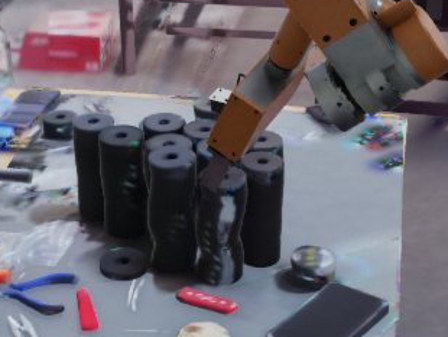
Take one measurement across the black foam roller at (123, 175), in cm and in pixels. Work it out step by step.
Real size ≈ 15.8 cm
Endpoints: (119, 124), (128, 238)
Size in the image = sqrt((128 - 119)^2 + (238 - 124)^2) = 114 px
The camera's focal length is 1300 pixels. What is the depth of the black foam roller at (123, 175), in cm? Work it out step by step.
Depth = focal length * real size / size in the image = 1300 * 15.8 / 114 = 180.2 cm
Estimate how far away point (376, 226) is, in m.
1.84
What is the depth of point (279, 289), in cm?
168.5
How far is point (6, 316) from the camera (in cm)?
163.4
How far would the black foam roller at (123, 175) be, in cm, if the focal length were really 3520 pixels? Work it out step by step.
Depth = focal length * real size / size in the image = 3520 * 15.8 / 114 = 487.9 cm
